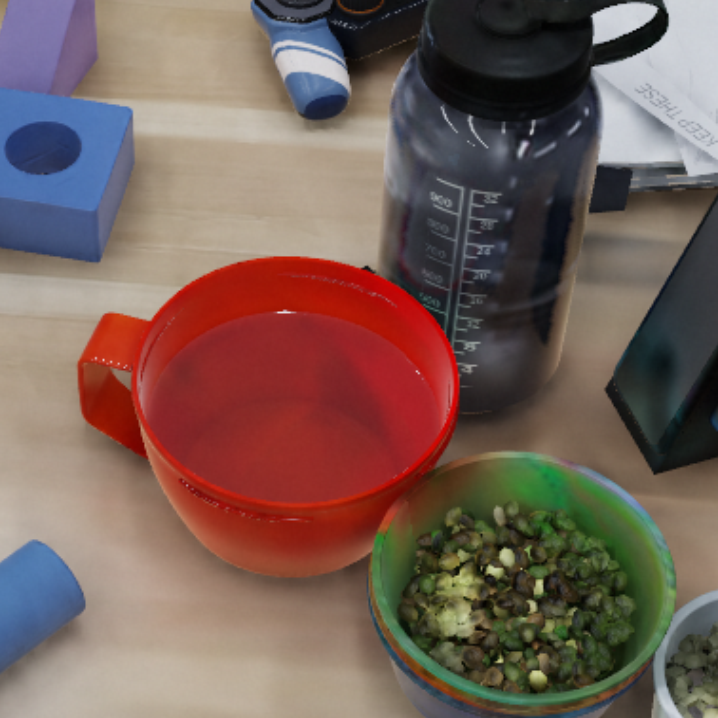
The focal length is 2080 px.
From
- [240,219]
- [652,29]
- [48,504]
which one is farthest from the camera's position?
[240,219]

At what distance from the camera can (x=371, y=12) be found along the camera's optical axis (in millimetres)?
1096

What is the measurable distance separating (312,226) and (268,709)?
28.2 cm

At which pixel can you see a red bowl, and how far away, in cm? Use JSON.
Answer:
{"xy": [247, 443], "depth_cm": 89.8}

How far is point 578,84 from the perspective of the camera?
844mm

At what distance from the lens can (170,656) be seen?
34.73 inches

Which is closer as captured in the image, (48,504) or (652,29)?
(652,29)

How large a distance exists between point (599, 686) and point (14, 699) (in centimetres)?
24.4

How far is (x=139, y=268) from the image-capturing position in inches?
40.44

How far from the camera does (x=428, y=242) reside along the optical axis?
0.890 m

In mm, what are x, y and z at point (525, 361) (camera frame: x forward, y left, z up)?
(947, -75, -1)

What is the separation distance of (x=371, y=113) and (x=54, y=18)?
0.174 meters

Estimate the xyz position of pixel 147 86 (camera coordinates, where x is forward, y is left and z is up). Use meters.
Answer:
(1.114, 0.114, 0.146)

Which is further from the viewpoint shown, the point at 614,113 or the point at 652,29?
the point at 614,113

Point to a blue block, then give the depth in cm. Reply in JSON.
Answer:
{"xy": [16, 126], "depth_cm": 103.6}

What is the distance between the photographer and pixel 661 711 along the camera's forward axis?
2.707 feet

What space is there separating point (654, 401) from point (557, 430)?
1.98 inches

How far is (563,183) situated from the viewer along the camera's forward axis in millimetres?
863

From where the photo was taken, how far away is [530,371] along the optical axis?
0.956m
